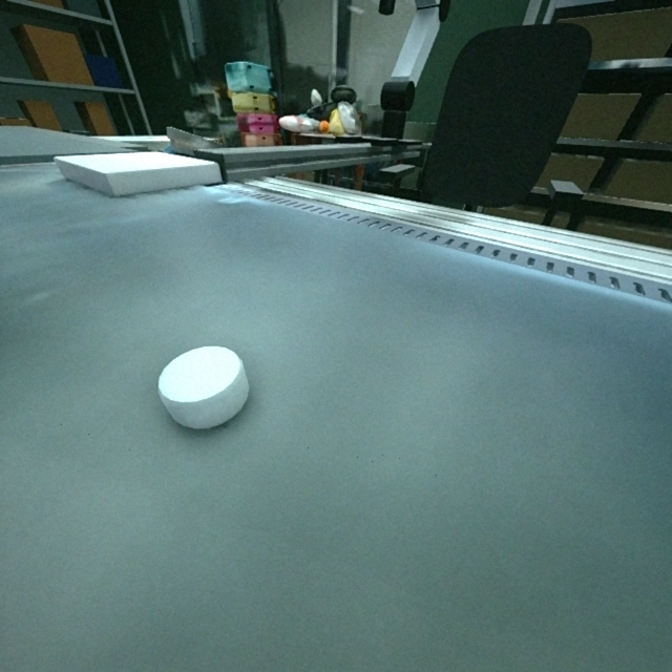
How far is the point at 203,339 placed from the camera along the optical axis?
102 millimetres

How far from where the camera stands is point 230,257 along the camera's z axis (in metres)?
0.161

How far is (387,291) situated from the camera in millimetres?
136

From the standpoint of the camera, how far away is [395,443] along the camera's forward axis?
0.235 feet

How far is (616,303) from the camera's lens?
13.4cm

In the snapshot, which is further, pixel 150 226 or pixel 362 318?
pixel 150 226

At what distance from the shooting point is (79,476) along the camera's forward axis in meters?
0.062

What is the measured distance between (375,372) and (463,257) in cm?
12.7

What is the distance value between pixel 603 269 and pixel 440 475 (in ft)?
0.645

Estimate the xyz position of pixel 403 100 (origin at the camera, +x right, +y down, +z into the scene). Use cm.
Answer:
(14.7, -51.1, 56.5)

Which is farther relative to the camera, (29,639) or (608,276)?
(608,276)

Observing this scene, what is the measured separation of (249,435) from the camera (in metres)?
0.072

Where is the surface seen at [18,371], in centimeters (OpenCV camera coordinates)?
(-10.5, 1.2, 8.7)

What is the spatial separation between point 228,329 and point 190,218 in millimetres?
165

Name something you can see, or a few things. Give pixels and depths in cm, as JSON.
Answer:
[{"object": "white cap", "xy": [195, 398], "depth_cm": 6.4}, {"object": "white board", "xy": [120, 182], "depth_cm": 25.8}]

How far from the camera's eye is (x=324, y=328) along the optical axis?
0.361 feet

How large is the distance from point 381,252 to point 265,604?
172 millimetres

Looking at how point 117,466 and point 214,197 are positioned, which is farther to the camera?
point 214,197
